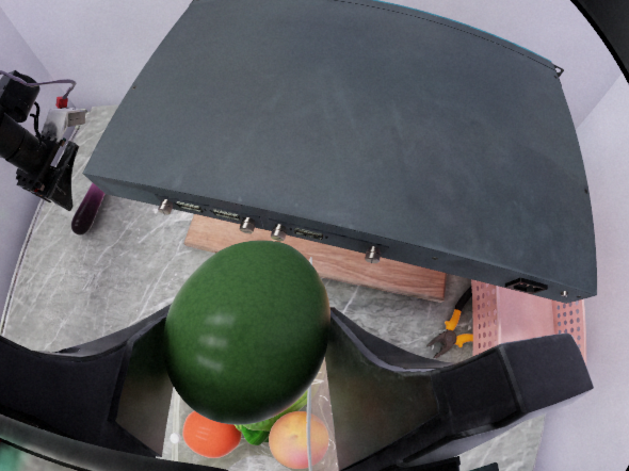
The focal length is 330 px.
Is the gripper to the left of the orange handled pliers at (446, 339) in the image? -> yep
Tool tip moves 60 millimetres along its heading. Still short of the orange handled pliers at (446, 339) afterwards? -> yep
